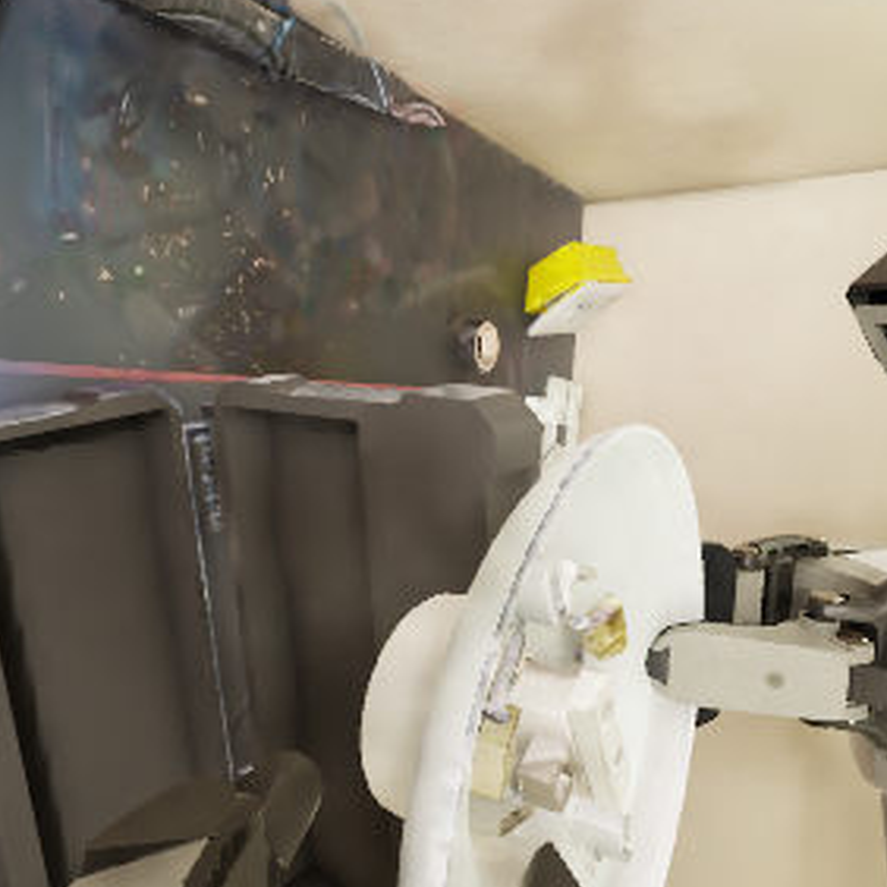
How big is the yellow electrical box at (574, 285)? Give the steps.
Actual span ~ 10.5 cm
Endpoints: (532, 314), (616, 258)
Span in the image = sqrt((616 - 532)**2 + (314 - 258)**2) = 101 px
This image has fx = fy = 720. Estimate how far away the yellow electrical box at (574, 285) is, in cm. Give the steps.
Depth = focal length * actual span / span in the image = 720 * 10.5 / 101 = 74.9 cm
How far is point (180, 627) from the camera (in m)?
0.391
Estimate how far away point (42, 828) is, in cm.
34.6
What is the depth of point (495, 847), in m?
0.163
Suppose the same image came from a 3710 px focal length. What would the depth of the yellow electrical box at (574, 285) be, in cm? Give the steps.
Depth = focal length * actual span / span in the image = 3710 * 10.5 / 101 = 385.7 cm
